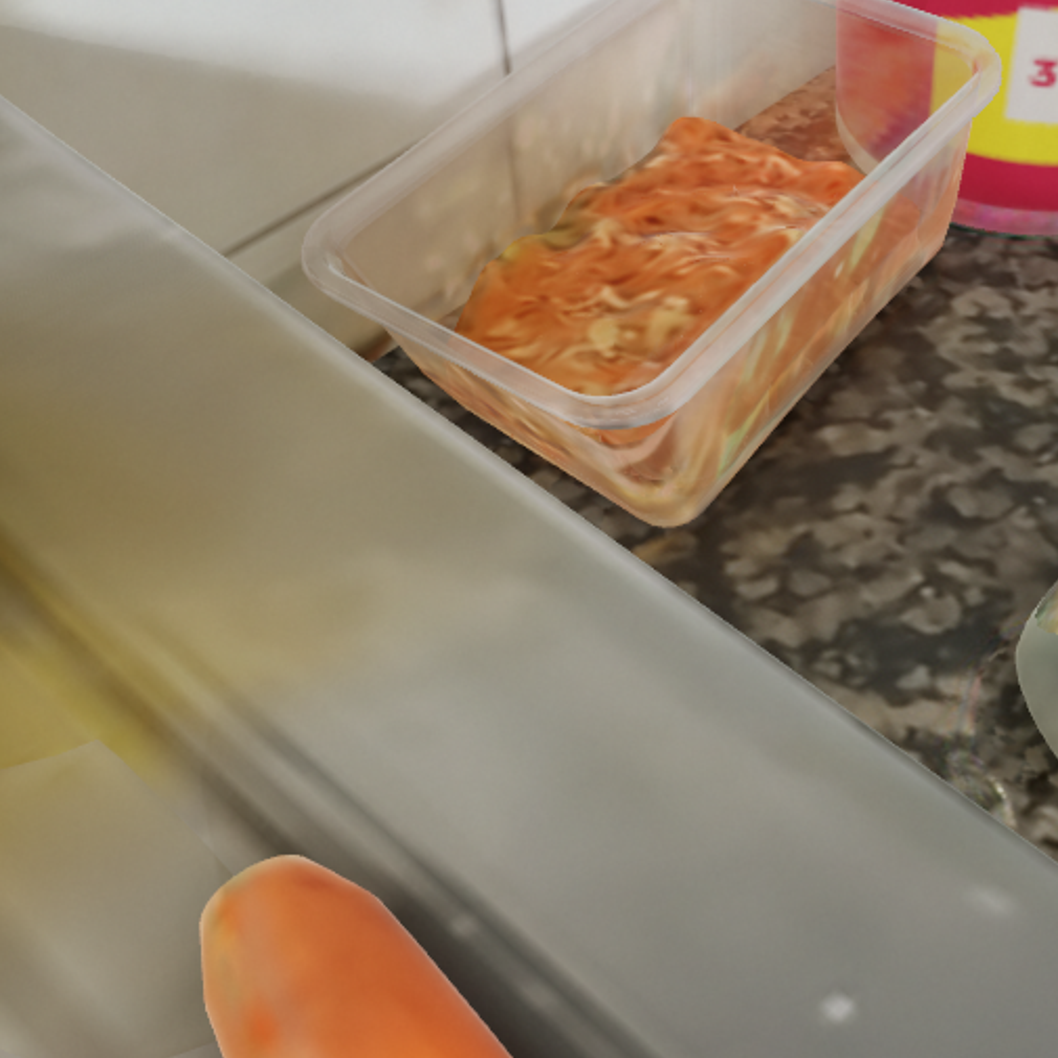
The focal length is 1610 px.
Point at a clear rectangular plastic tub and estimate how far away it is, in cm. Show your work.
Pixel: (832, 36)
Edge pixels: (533, 56), (850, 342)
Apparent size = √((850 - 533)² + (342 - 56)²) = 427 px
True size ≈ 14.1 cm
Distance = focal length · true size / apparent size = 1610 · 14.1 / 427 = 53.2 cm
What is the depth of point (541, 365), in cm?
51.8
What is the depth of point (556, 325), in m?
0.53
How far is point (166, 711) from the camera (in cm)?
24.6
